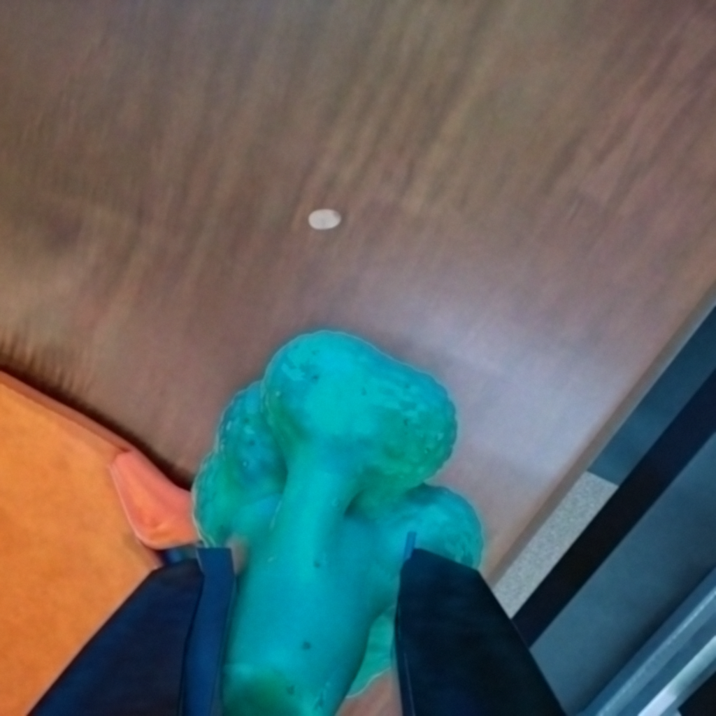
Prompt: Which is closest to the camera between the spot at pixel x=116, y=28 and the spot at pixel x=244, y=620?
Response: spot at pixel x=244, y=620

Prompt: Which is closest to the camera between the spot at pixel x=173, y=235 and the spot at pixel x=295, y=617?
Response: spot at pixel x=295, y=617

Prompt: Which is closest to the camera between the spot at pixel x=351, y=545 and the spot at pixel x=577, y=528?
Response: spot at pixel x=351, y=545

